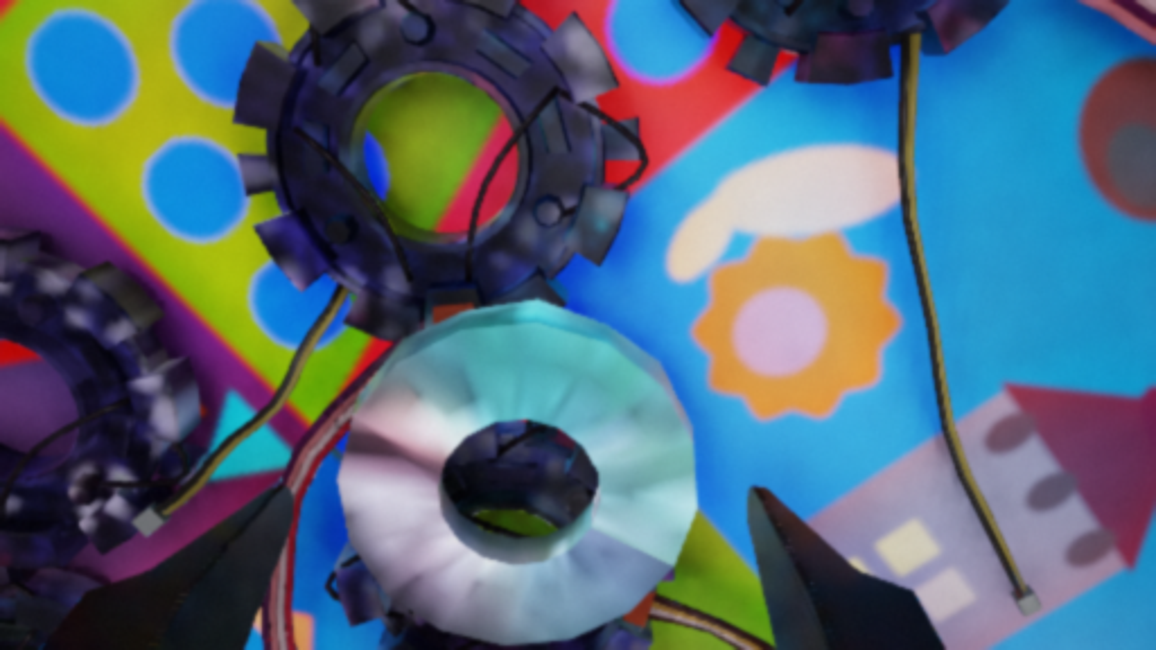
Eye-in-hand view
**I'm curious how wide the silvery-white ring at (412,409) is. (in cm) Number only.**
5.9

